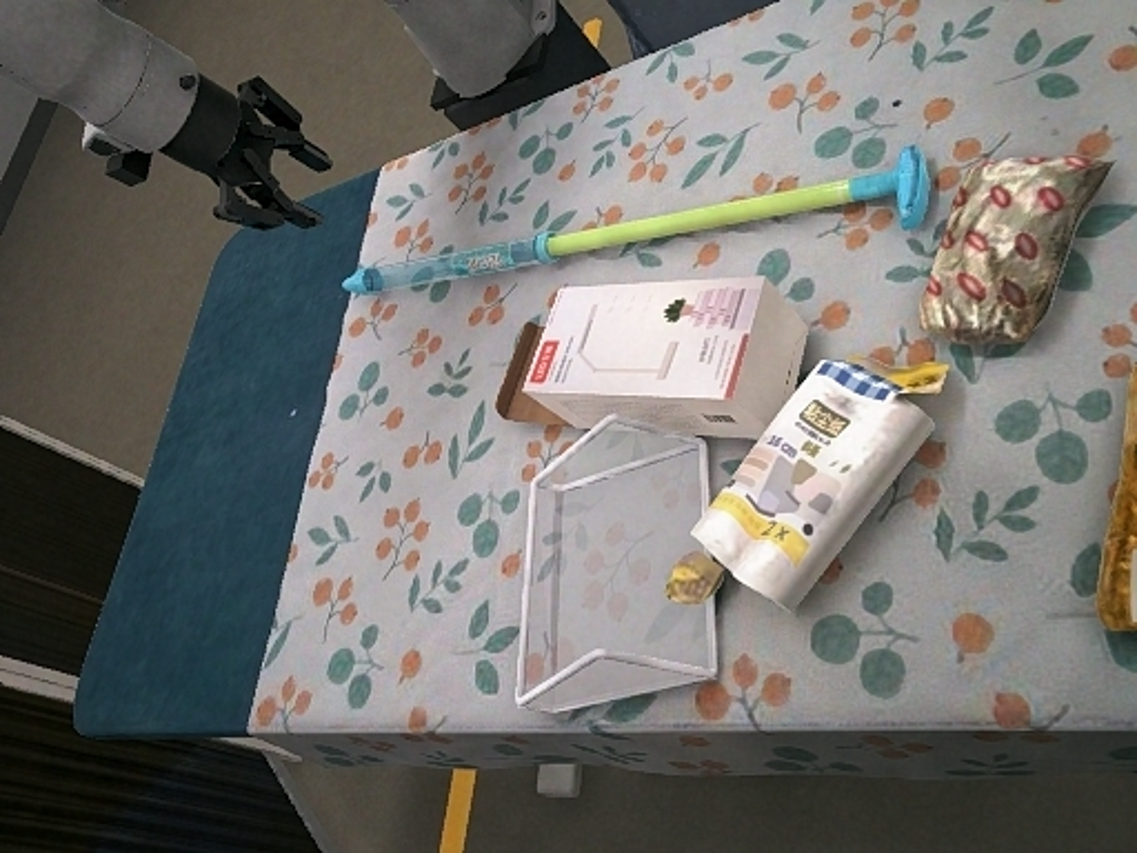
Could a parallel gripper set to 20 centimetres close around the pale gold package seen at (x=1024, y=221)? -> Yes
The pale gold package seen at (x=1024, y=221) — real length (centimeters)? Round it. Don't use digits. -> Fifteen centimetres
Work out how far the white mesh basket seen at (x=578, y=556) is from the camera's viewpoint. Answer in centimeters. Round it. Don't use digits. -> Eighty-five centimetres
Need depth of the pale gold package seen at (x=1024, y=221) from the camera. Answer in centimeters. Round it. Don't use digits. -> Seventy-two centimetres
